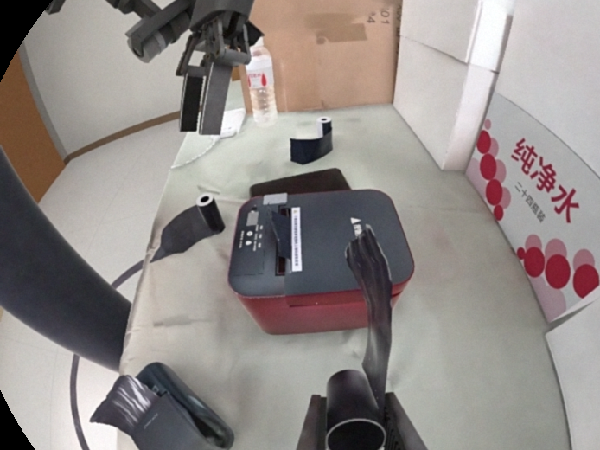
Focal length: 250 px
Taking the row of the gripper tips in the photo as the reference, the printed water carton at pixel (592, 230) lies above it.
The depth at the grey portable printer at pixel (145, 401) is 15.4 cm.
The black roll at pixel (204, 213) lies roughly 31.0 cm from the fingertips.
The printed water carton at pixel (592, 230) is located 32.5 cm from the end effector's fingertips.
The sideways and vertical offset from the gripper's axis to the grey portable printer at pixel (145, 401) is 18.5 cm left and 6.3 cm down.
